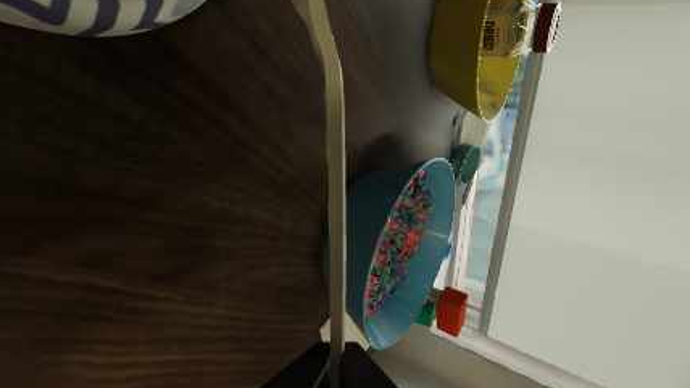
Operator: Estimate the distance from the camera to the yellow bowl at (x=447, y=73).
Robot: 358 mm
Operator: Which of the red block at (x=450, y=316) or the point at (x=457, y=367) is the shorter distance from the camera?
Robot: the red block at (x=450, y=316)
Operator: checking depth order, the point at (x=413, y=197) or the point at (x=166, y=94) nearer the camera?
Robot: the point at (x=166, y=94)
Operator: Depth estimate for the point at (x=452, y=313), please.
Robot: 444 mm
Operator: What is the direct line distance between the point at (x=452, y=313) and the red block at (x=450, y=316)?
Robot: 8 mm
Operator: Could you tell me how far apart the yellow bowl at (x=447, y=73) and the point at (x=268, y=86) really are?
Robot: 212 mm
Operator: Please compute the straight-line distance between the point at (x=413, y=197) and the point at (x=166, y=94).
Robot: 211 mm
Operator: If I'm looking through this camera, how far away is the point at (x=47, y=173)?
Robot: 142 mm
